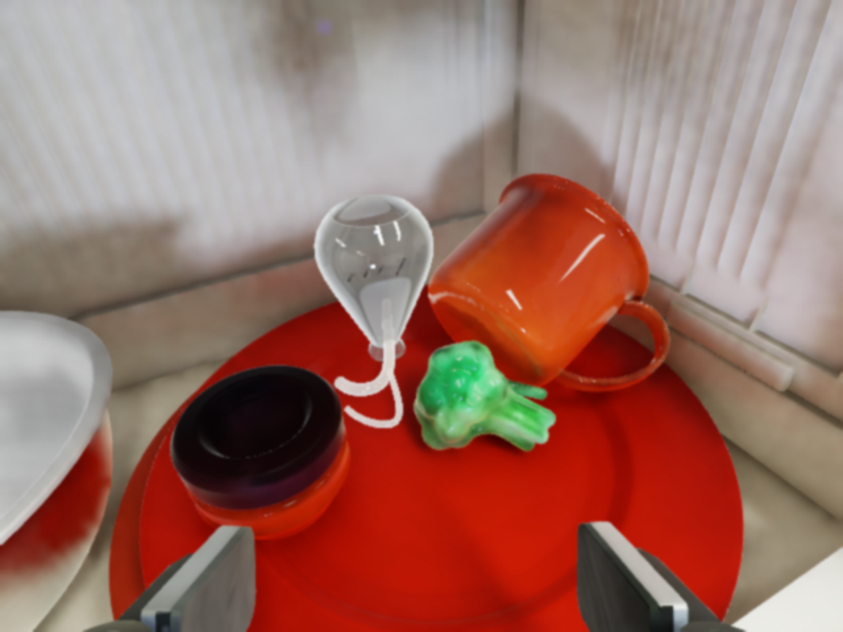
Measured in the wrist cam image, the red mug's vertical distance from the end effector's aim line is 6.0 centimeters up.
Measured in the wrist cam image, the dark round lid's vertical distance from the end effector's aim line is 0.8 centimeters up.
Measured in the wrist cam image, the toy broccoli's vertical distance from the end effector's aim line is 1.8 centimeters up.
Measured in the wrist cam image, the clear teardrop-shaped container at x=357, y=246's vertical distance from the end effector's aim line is 8.7 centimeters up.
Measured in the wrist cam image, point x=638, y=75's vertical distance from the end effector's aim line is 16.9 centimeters up.
